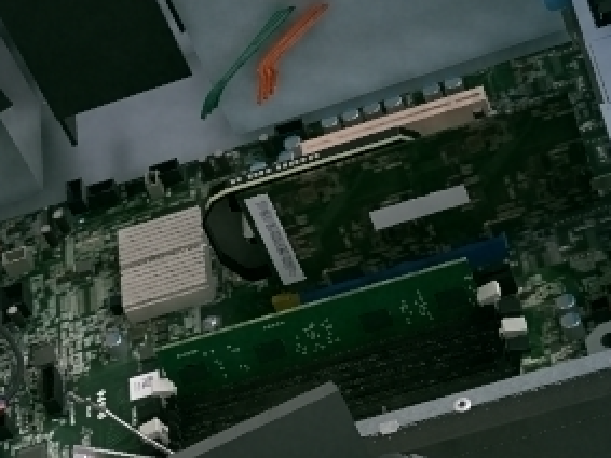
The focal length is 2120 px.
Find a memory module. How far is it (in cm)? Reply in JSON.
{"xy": [370, 320], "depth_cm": 86.7}
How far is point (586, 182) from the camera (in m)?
0.862
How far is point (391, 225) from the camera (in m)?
0.876
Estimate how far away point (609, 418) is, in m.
0.640
